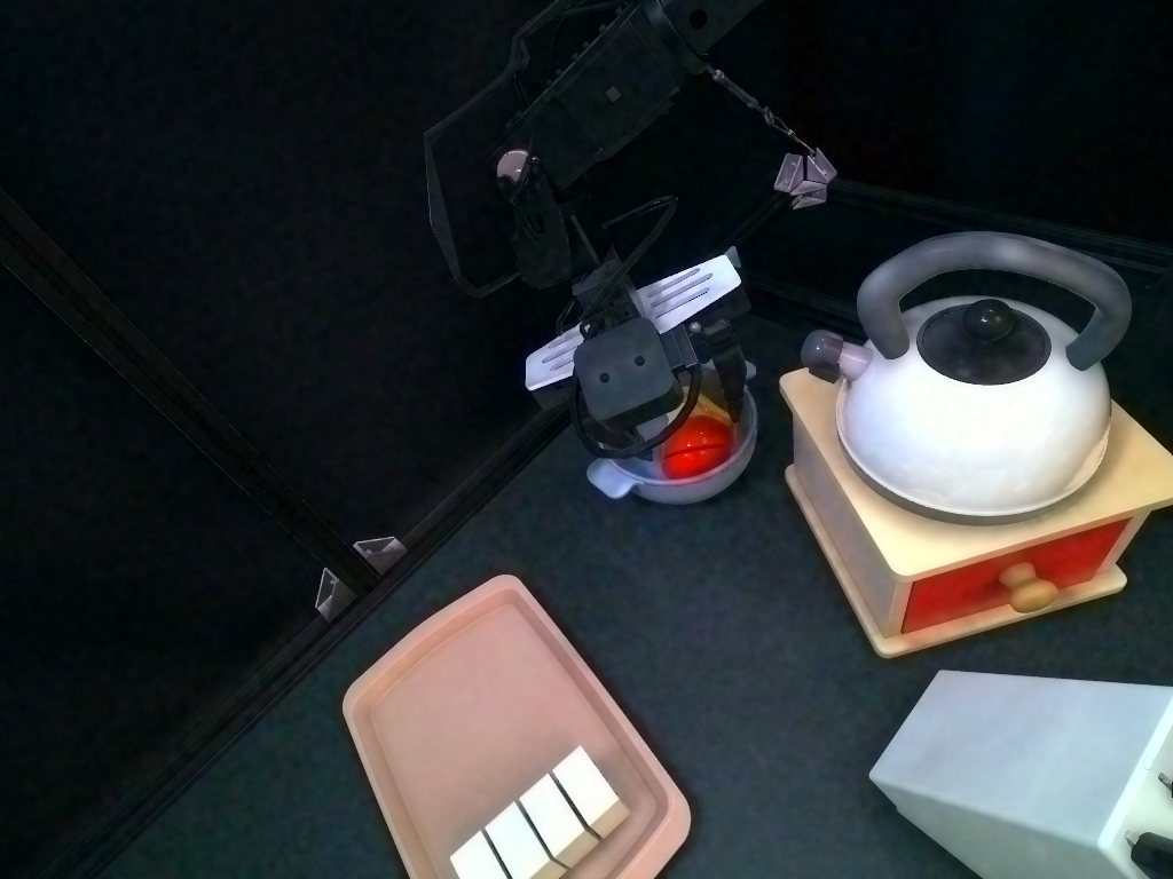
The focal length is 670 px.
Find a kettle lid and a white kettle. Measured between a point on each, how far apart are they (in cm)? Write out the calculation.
Kettle lid: pixel (992, 330), depth ≈ 29.9 cm
White kettle: pixel (965, 430), depth ≈ 30.1 cm
Gap across the image ≈ 4.7 cm
Depth gap = 30.1 − 29.9 = 0.2 cm
Straight-line distance = √(gap across the image² + depth gap²) = √(4.7² + 0.2²) = 4.7 cm
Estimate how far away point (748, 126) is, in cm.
63.9
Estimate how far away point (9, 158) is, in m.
0.284
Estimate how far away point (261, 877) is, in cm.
41.1
